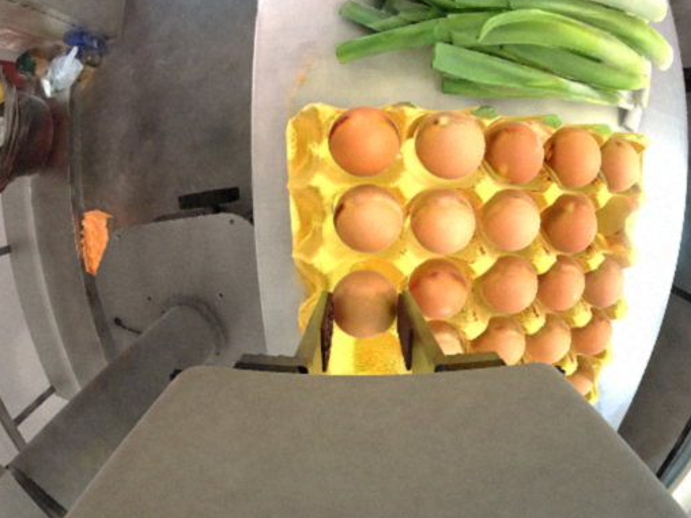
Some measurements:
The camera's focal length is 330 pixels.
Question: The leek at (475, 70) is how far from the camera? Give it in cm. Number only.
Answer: 18.8

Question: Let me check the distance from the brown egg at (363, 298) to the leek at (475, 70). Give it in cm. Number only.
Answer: 17.3

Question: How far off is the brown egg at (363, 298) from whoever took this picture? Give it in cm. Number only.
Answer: 18.4

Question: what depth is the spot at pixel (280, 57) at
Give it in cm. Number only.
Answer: 22.3

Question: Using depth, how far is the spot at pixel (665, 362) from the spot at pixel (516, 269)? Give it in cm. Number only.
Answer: 100.4

